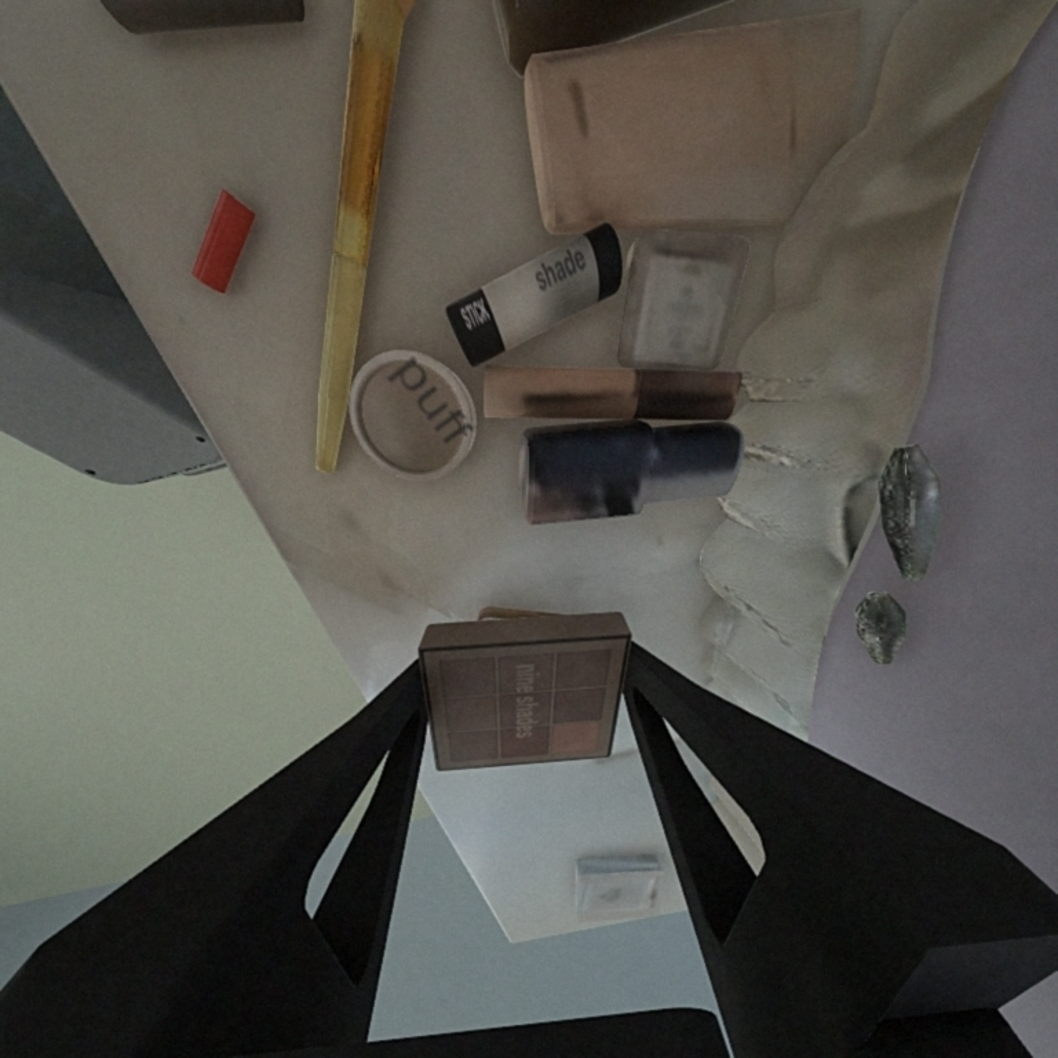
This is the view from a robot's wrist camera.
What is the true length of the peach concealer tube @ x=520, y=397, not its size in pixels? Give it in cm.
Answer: Approximately 6.1 cm
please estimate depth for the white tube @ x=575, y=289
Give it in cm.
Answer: Approximately 11.0 cm
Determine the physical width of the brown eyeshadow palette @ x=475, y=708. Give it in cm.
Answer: Approximately 6.3 cm
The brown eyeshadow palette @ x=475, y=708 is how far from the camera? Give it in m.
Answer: Approximately 0.102 m
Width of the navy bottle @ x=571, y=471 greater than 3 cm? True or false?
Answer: True
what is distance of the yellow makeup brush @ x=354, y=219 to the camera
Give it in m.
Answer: Approximately 0.107 m
